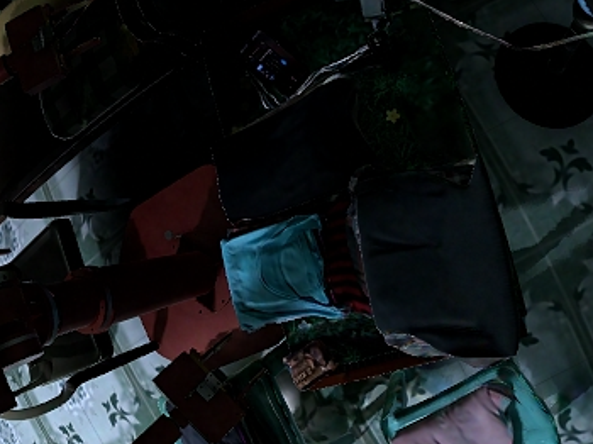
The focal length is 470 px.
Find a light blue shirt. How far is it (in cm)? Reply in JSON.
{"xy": [261, 268], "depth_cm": 89.5}
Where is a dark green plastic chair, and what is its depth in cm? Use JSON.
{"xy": [265, 399], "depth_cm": 112.7}
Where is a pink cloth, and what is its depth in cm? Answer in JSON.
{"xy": [482, 421], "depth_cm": 100.4}
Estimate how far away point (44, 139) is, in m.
1.136
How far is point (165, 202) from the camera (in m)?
1.312
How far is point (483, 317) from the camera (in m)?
0.731
